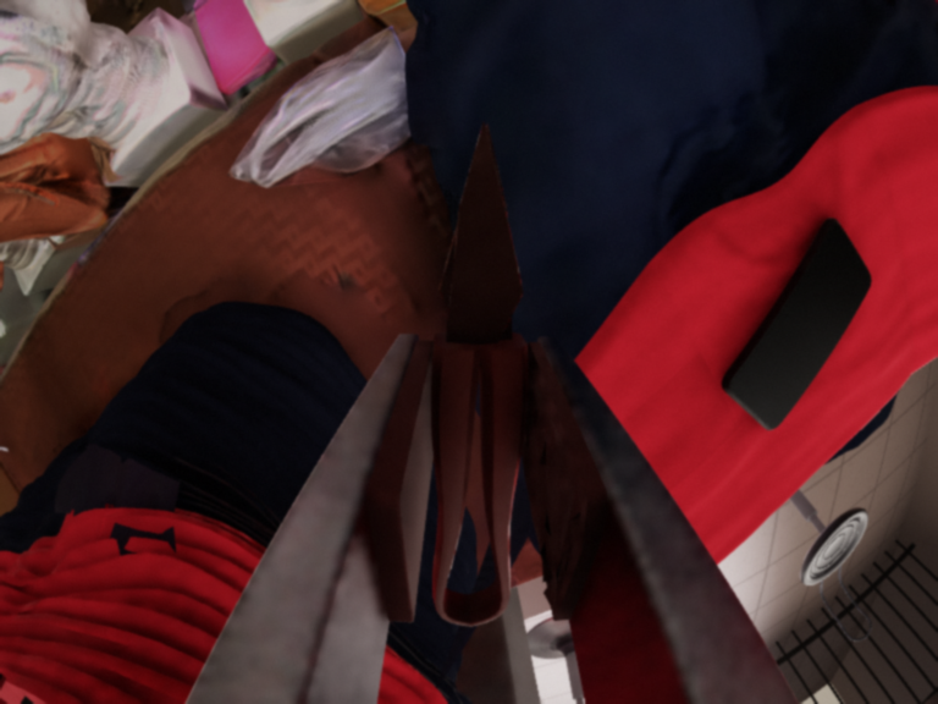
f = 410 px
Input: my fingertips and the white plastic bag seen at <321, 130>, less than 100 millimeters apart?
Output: no
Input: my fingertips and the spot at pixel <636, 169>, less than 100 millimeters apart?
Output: no
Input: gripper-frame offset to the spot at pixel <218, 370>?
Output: left 167 millimeters, down 62 millimeters, forward 150 millimeters
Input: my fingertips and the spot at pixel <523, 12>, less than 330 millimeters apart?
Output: yes
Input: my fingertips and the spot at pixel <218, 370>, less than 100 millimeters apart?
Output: no
